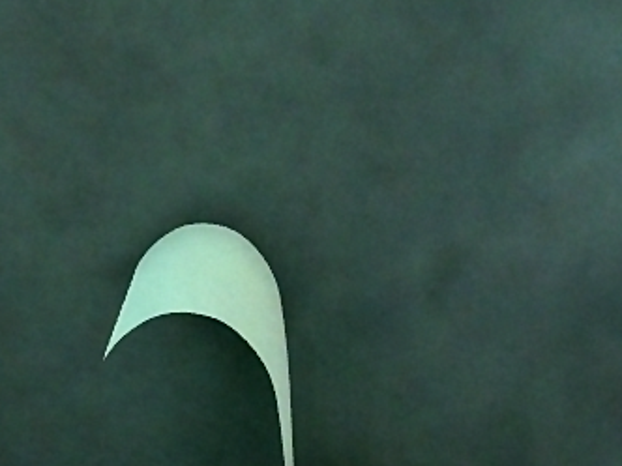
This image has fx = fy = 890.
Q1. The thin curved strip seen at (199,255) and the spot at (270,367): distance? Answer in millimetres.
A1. 13 mm.

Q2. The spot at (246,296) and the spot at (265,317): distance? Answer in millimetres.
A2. 3 mm.

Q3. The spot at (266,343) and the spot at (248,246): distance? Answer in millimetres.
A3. 14 mm.

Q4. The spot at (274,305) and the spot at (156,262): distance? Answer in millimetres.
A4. 12 mm.

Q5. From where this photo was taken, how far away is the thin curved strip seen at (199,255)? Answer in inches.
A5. 3.3 in.

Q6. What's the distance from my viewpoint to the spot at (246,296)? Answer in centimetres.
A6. 8.2 cm.

